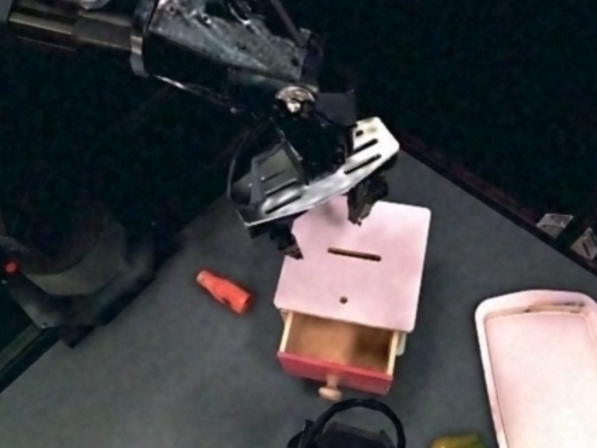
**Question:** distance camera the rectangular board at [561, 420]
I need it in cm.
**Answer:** About 56.4 centimeters

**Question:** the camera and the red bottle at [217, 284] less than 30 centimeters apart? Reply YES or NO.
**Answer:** NO

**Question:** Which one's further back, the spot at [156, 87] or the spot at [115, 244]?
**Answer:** The spot at [156, 87]

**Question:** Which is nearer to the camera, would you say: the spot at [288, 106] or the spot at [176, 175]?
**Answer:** The spot at [288, 106]

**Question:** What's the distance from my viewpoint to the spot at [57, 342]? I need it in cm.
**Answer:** About 66.3 centimeters

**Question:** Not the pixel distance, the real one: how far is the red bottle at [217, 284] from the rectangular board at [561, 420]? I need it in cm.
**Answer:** About 43.3 centimeters

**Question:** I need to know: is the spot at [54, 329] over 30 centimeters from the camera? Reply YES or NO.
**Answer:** YES

